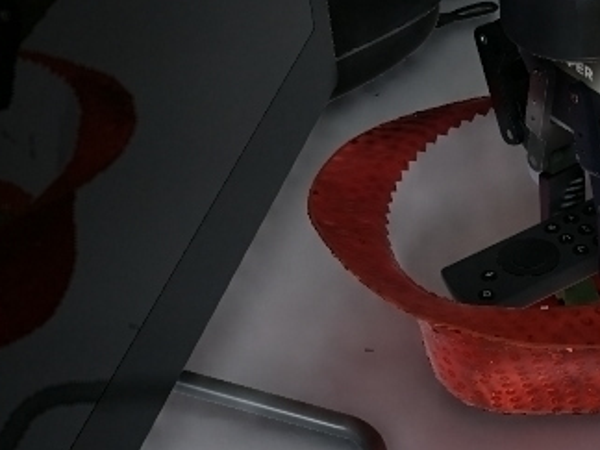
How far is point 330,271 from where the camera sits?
102.0 centimetres

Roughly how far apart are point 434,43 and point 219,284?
1.009 ft

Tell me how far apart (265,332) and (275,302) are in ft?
0.077

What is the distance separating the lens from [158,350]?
34.53 inches

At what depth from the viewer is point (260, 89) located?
3.203 ft

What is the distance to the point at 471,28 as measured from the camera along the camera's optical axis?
1197 mm

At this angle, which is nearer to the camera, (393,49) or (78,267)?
(78,267)

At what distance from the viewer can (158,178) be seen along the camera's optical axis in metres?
0.862

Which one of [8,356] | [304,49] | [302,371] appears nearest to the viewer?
[8,356]

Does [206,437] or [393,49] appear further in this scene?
[393,49]

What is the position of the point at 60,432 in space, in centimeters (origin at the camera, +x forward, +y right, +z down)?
(78.8, -9.7, 8.4)

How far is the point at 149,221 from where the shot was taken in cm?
85.6

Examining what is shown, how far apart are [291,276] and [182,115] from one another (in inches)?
6.50

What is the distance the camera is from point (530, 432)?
0.910m

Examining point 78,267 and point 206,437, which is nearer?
point 78,267

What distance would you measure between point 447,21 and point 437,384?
12.63 inches

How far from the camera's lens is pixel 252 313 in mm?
999

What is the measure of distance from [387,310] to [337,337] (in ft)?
0.105

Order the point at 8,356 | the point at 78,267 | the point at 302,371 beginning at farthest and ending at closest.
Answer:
the point at 302,371 → the point at 78,267 → the point at 8,356

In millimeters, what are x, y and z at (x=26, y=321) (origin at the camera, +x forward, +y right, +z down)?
(751, -106, 37)

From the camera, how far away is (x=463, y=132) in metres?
0.949

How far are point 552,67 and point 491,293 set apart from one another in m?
0.105

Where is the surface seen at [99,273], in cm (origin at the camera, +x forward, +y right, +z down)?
(81.1, -8.4, 2.0)
